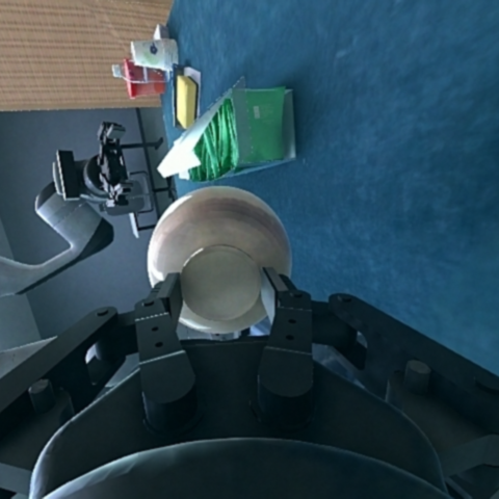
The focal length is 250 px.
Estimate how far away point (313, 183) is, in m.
0.35
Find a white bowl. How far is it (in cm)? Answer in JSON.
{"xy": [229, 234], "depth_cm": 15.2}
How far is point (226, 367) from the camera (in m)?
0.07
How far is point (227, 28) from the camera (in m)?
0.47
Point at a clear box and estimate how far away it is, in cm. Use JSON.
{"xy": [261, 108], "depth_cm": 33.9}
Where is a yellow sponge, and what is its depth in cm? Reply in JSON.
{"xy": [184, 106], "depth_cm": 65.5}
